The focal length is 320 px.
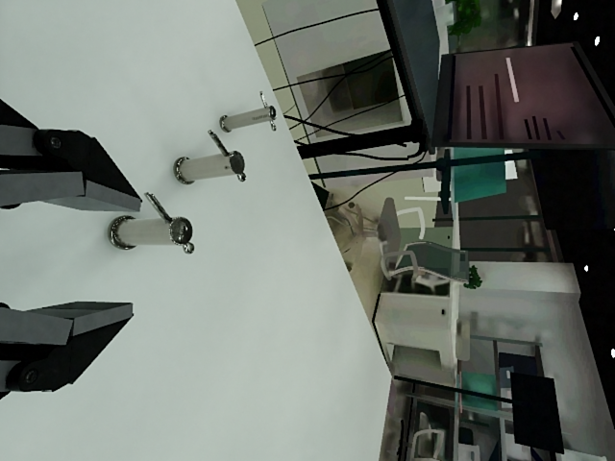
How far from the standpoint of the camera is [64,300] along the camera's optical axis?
0.21 metres

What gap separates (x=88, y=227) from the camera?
223 millimetres

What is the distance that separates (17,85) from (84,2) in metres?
0.08

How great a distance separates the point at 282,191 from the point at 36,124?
283mm

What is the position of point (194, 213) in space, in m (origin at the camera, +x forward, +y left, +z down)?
(0.307, 0.109, -0.016)

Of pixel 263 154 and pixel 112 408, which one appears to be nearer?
pixel 112 408

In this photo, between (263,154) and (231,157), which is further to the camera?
(263,154)

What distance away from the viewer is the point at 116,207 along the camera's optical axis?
5.38 inches

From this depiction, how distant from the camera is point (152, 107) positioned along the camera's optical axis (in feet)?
0.88

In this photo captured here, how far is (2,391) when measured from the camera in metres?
0.09

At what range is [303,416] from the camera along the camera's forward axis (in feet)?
1.59

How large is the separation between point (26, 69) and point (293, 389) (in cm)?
45.0

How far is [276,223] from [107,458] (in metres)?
0.29

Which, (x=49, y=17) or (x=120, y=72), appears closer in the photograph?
(x=49, y=17)

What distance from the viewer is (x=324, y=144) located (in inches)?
30.29

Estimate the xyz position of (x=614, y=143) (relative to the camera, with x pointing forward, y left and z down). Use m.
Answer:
(0.406, -0.393, -0.111)

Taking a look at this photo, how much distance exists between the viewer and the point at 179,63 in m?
0.29
